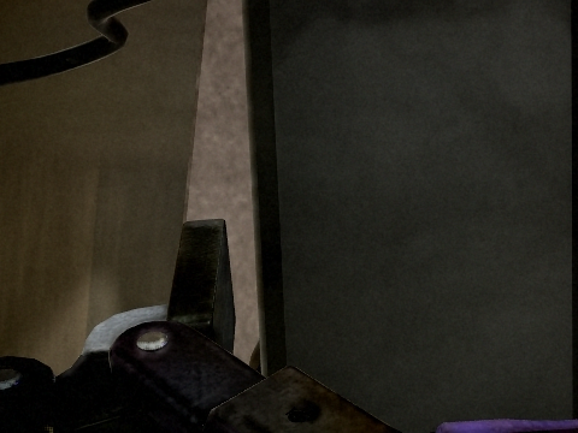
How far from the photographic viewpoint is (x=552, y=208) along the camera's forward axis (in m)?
0.16

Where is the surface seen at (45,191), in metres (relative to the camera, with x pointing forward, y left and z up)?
(0.932, 0.260, 0.026)

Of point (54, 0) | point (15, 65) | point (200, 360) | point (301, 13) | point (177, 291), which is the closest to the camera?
point (200, 360)

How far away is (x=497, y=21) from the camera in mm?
156

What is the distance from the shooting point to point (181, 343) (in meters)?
0.11

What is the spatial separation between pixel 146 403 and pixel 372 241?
6.7cm

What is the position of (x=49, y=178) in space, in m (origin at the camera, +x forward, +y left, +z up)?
(0.930, 0.254, 0.040)

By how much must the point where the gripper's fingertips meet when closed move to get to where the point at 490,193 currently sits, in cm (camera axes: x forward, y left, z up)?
(-1.1, -0.6, 0.7)

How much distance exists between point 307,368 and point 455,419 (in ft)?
0.10

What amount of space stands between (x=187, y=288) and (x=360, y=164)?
0.04 metres

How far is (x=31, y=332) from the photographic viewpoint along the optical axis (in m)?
0.95

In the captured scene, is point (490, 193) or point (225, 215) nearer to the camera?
point (490, 193)

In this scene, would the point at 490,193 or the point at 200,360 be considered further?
the point at 490,193

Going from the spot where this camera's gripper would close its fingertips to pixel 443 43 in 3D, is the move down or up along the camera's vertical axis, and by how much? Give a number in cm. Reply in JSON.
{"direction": "up", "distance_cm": 3.4}

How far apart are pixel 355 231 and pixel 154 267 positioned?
0.80 m

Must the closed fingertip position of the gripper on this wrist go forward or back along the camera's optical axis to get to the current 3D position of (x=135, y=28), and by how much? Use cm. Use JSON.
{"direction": "forward", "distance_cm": 73.7}

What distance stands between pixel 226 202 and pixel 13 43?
0.28 m

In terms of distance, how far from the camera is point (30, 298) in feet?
3.11

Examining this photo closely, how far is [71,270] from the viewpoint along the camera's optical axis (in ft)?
3.10

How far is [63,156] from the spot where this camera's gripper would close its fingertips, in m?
0.81

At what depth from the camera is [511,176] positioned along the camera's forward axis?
15.9cm

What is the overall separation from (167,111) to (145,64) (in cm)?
5.4

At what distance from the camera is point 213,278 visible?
133 mm

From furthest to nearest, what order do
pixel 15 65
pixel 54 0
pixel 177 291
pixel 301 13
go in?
pixel 54 0
pixel 15 65
pixel 301 13
pixel 177 291

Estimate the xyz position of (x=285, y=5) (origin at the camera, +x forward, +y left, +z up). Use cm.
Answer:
(15.6, 0.1, 3.8)

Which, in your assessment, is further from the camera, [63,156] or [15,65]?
[63,156]

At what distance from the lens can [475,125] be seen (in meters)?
0.16
